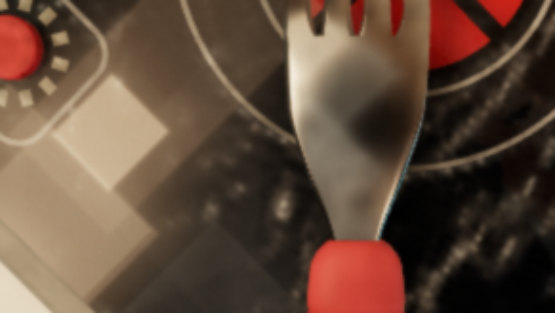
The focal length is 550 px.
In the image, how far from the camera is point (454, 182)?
10.4 cm

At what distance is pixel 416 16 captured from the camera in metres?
0.09

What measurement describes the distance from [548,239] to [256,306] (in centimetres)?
6.0

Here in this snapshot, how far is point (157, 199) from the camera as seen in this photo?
11.8cm

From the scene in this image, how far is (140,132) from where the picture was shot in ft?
0.39

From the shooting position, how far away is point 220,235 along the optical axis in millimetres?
115

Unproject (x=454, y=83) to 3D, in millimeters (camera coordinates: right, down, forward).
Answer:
(35, -15, 104)

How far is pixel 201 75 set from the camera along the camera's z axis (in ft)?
0.38

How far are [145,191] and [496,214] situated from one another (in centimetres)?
7.0

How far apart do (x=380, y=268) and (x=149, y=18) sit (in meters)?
0.07

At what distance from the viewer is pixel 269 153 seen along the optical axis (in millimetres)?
113

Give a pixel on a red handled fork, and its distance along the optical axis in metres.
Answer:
(346,168), 0.099 metres

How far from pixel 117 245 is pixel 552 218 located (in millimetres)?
87

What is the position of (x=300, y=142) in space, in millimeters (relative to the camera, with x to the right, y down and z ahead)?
(5, -3, 100)

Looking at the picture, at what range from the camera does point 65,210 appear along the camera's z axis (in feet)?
0.40
